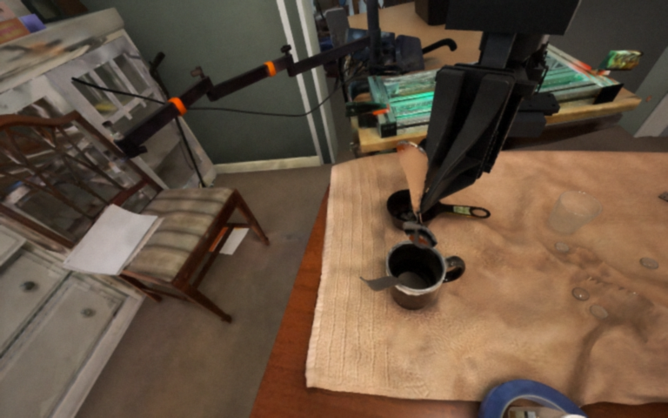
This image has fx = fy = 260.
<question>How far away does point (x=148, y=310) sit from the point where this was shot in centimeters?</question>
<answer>Roughly 133.8 centimetres from the viewpoint.</answer>
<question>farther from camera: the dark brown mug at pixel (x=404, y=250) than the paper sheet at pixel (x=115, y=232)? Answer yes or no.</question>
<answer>no</answer>
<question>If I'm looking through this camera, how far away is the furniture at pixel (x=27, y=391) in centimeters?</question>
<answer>Approximately 92.9 centimetres.</answer>
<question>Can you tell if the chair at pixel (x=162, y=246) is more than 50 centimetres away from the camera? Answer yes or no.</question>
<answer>yes</answer>
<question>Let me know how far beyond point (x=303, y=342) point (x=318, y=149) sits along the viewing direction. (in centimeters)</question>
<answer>Estimated 142.9 centimetres.</answer>
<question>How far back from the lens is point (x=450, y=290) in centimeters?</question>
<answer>Approximately 38.6 centimetres.</answer>
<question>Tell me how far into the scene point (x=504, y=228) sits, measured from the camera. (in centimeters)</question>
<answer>Estimated at 43.5 centimetres.</answer>
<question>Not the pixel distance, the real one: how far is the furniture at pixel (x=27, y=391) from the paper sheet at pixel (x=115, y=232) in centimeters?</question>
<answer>Approximately 61.8 centimetres.</answer>
